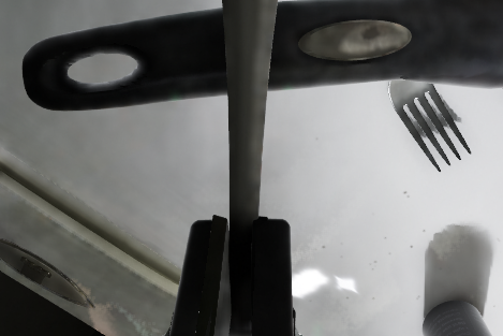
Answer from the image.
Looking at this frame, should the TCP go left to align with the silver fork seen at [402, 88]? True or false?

False.

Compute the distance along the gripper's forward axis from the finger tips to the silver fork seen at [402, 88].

Approx. 0.205 m.

